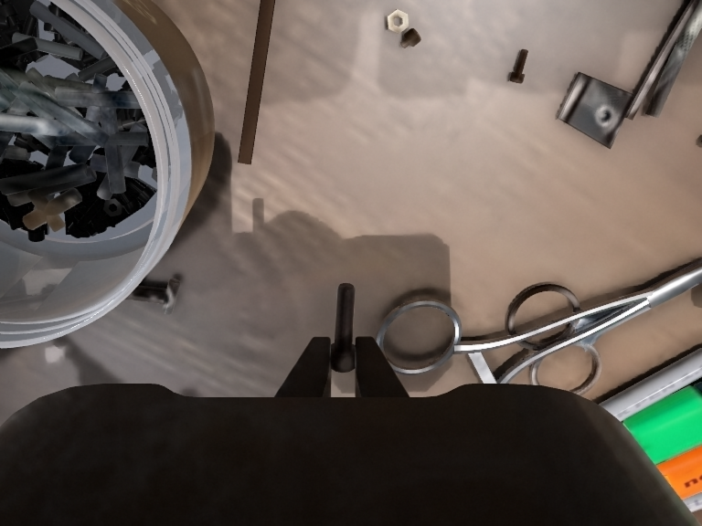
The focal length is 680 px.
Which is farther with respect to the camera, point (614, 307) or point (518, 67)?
point (614, 307)

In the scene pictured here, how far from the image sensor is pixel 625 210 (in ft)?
0.859

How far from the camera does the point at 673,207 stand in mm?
263

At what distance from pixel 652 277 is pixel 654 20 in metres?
0.098

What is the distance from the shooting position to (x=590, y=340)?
0.908 feet

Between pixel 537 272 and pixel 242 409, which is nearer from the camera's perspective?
pixel 242 409

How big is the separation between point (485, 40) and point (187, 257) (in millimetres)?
133

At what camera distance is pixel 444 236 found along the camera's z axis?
261mm

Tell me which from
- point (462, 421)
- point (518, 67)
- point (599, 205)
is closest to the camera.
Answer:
point (462, 421)

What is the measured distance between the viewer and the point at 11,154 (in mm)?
224

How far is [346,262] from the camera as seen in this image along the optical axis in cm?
26.2

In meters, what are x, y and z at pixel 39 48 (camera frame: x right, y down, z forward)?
(-0.096, -0.066, 0.210)

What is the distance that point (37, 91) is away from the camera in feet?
0.694

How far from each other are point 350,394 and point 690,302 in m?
0.143

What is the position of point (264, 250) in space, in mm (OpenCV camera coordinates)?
(-33, -5, 258)

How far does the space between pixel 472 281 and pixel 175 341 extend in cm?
11.9

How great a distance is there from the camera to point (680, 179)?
0.259 metres

